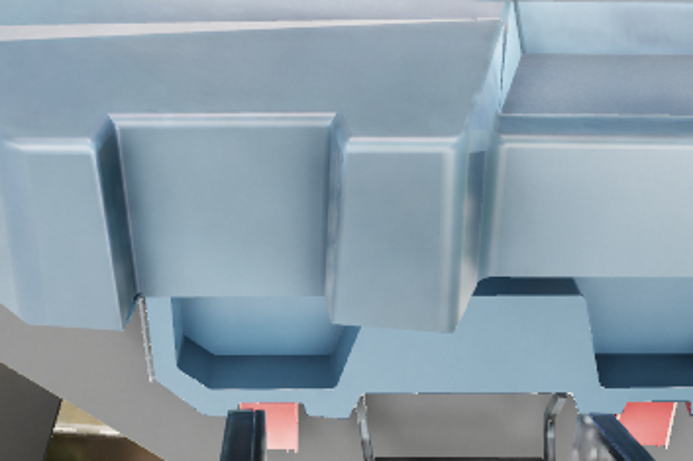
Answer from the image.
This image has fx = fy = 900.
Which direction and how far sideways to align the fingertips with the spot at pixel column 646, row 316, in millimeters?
Right 205 mm.

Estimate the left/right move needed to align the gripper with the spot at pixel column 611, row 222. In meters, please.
Right 0.047 m.

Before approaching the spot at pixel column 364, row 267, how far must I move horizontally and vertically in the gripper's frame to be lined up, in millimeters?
Left 8 mm / up 31 mm.

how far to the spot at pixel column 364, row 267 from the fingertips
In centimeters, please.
About 3.8 cm.

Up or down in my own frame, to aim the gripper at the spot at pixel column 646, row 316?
Down.

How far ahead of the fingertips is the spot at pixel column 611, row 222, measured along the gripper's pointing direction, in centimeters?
About 3.5 cm.

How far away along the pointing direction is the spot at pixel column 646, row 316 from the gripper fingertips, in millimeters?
About 373 mm.

